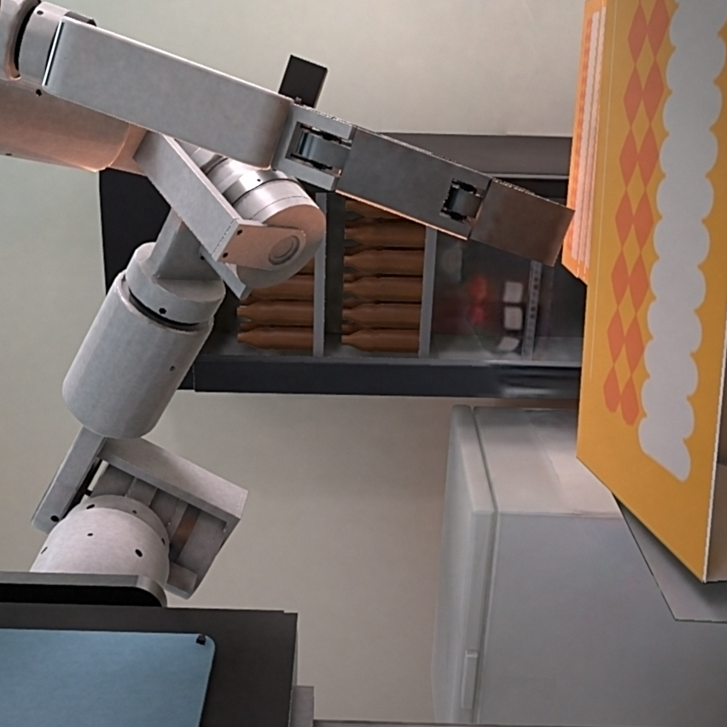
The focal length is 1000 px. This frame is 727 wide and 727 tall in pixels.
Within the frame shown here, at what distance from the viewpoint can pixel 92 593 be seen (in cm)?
73.4

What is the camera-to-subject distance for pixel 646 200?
0.458 feet

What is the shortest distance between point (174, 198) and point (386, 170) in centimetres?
27.8

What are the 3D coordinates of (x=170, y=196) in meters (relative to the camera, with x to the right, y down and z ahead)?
(-0.148, -0.128, 0.761)

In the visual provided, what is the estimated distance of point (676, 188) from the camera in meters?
0.129

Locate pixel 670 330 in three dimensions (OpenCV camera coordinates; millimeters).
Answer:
(40, -4, 130)

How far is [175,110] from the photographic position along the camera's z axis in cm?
51.5

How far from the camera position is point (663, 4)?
13.4cm

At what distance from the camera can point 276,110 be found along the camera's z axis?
519 mm

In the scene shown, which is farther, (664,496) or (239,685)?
(239,685)

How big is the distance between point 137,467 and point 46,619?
0.254m

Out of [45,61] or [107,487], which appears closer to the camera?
[45,61]

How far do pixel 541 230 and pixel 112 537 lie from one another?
485mm

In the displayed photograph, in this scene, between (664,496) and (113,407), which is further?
(113,407)

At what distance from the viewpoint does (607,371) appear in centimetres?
15.6

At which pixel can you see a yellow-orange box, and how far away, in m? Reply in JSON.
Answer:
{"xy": [596, 13], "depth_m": 0.605}

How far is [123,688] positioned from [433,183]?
36.5 cm

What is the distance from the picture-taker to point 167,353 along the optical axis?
2.774ft
